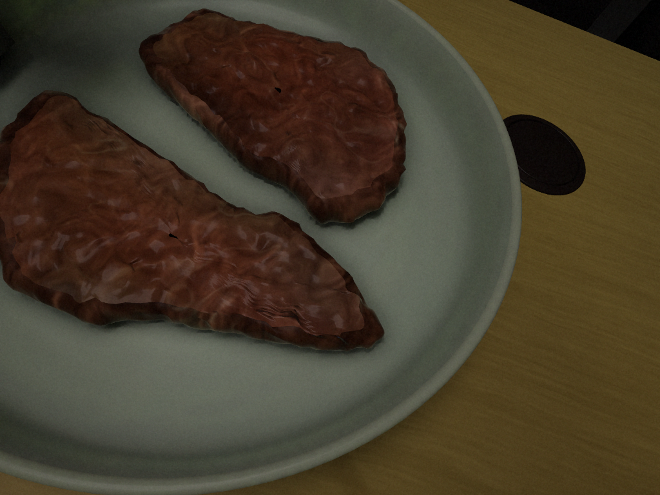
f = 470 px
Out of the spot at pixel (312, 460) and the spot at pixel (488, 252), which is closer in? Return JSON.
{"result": "spot at pixel (312, 460)"}
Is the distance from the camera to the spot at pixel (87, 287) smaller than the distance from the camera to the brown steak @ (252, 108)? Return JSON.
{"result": true}
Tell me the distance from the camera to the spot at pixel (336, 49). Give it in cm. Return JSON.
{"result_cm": 19.8}
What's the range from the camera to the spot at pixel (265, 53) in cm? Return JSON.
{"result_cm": 19.0}
